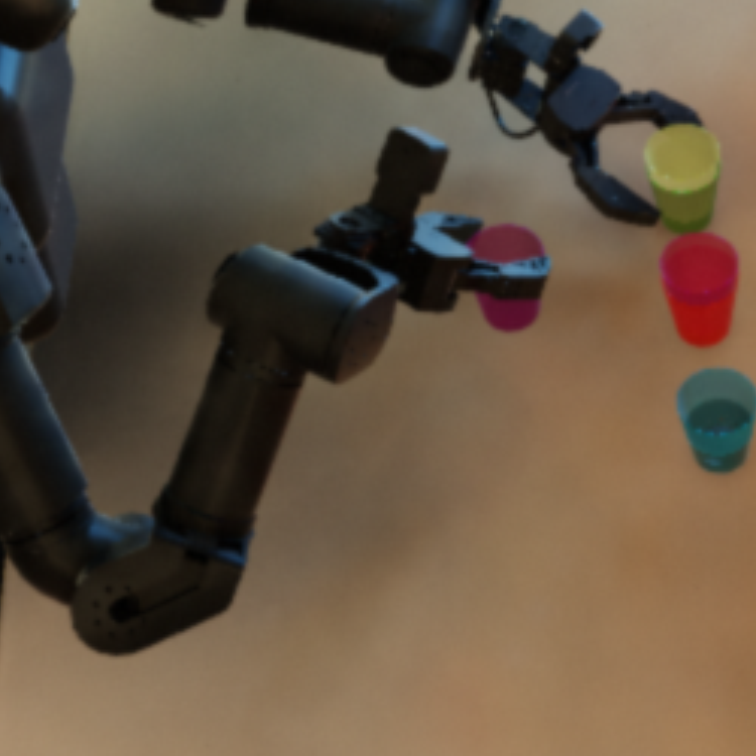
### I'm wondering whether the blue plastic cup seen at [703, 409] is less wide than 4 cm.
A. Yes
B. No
B

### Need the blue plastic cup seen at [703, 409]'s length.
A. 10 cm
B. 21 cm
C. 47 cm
A

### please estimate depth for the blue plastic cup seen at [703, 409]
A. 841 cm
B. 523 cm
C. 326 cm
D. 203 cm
D

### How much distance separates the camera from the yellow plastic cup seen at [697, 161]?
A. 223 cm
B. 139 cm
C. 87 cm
A

